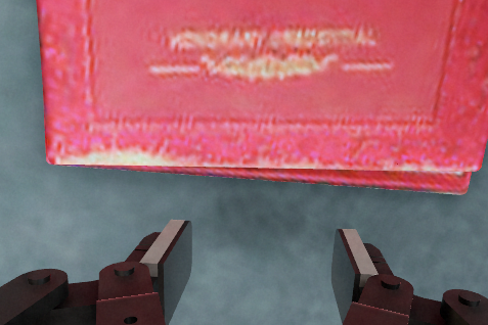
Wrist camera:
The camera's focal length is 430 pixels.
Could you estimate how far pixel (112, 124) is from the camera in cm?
15.0cm
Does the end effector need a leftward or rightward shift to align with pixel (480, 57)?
right
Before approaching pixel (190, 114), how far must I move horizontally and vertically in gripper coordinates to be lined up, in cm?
left 2.5cm, up 4.8cm
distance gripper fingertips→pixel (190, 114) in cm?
5.5cm
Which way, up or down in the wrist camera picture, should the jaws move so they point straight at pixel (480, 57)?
up
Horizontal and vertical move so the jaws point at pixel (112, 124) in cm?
left 5.3cm, up 4.5cm
